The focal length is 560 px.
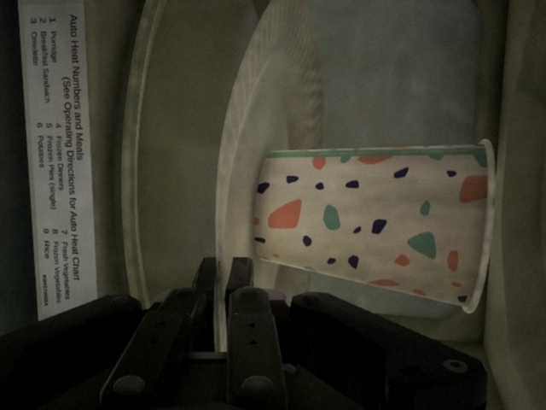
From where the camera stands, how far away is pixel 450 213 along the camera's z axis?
0.823ft

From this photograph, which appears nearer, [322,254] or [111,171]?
[111,171]

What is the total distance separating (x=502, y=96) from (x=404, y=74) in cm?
7.9

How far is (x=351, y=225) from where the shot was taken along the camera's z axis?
0.265 metres

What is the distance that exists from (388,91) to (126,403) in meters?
0.411

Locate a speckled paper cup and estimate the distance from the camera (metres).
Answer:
(379, 215), 0.260 metres

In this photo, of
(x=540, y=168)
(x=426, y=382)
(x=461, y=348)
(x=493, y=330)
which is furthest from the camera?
(x=461, y=348)

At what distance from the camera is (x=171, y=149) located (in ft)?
0.918

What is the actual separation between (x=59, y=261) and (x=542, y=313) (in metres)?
0.300

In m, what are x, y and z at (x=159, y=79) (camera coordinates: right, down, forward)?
(-0.053, -0.059, 0.263)

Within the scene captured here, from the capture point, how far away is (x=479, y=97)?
45.5cm

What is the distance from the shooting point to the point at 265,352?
0.122 m

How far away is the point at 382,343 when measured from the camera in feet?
0.444

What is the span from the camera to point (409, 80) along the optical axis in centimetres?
46.8

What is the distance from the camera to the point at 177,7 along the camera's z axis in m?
0.280

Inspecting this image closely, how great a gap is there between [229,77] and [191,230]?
0.111 metres

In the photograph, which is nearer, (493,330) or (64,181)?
(64,181)

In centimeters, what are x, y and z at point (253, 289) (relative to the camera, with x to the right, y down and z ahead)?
(-0.6, 2.5, 16.4)
